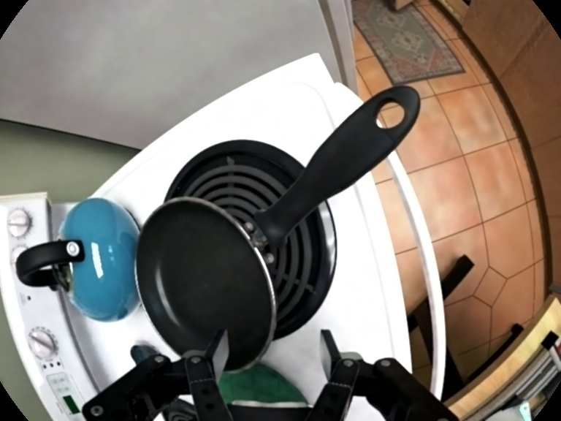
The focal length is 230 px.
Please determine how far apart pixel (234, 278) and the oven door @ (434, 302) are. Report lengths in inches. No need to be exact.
10 inches
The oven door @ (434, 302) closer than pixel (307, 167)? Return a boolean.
false
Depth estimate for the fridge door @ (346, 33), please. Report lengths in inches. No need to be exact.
16 inches
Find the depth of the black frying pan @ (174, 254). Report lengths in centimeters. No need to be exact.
27 centimeters
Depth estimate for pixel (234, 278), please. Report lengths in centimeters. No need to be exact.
23 centimeters
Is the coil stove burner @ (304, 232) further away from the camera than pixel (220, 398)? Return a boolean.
true
